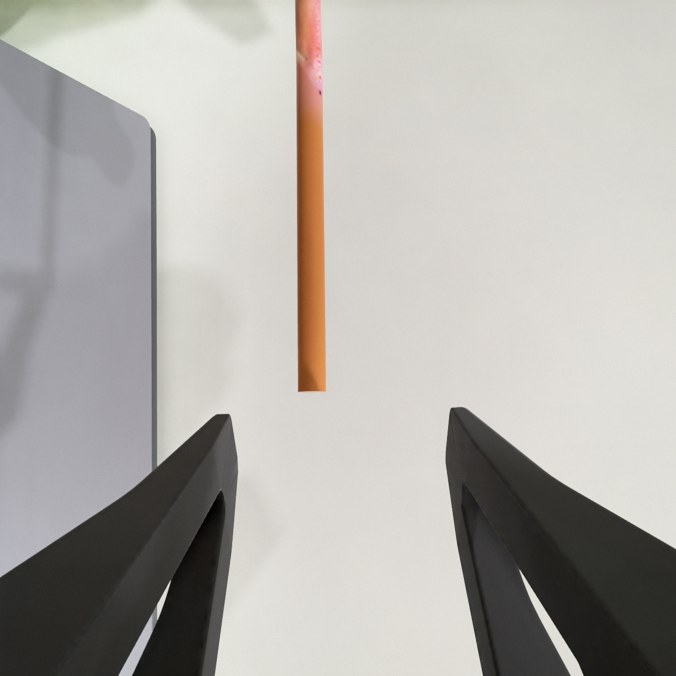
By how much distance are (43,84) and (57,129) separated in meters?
0.022

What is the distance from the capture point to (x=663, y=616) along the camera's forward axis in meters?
0.052

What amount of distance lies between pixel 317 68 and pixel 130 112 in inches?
9.23

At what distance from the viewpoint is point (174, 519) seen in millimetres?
77

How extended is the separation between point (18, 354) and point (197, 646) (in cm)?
22.8

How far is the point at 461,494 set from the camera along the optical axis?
0.343ft

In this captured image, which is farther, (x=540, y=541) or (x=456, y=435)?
(x=456, y=435)

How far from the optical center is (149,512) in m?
0.074

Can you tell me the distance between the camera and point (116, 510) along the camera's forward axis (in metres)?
0.074

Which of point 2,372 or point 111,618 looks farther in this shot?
point 2,372

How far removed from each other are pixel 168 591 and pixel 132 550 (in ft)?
0.120

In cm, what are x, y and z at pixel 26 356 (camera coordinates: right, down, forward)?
(-14.8, 0.9, 27.9)

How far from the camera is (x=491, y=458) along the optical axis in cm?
8.7

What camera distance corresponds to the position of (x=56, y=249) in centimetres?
29.9

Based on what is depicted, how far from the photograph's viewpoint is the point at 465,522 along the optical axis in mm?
103

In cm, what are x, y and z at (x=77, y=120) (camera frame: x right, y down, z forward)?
(-14.0, -11.7, 31.8)

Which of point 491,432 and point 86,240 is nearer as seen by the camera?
point 491,432
